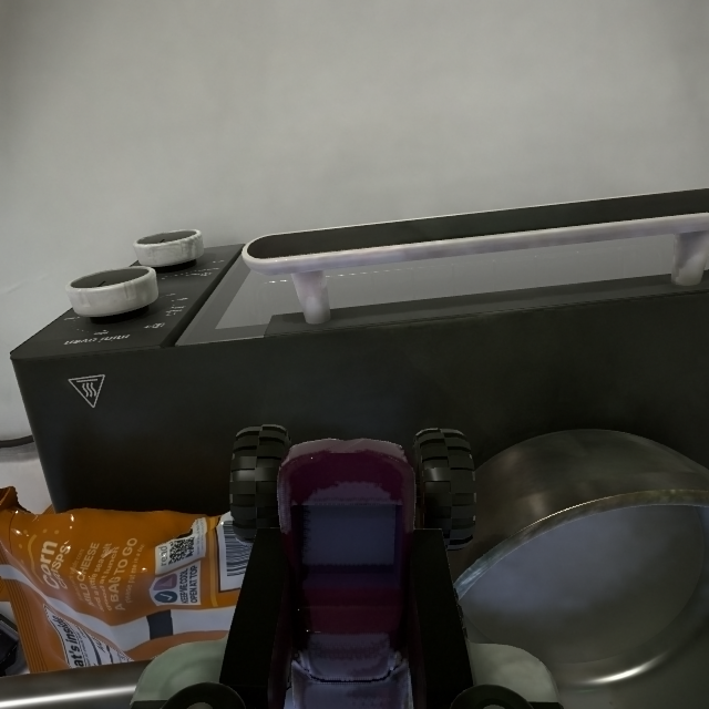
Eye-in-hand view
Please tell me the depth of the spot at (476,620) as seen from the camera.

Roughly 27.8 cm.

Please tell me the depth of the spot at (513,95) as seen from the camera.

Roughly 40.9 cm.

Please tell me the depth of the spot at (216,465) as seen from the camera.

Roughly 26.8 cm.

